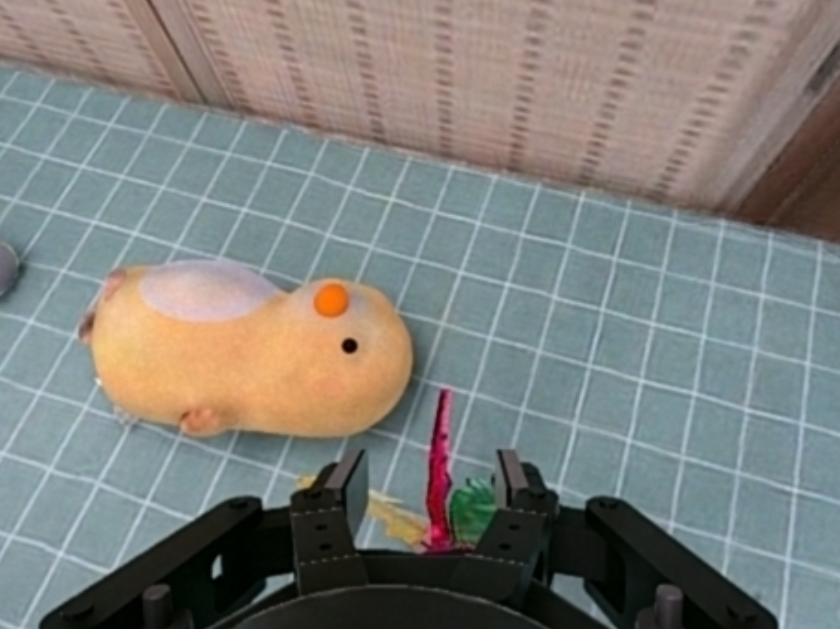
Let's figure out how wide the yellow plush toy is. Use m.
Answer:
Approx. 0.108 m.
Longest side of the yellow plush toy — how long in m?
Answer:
Approx. 0.192 m.
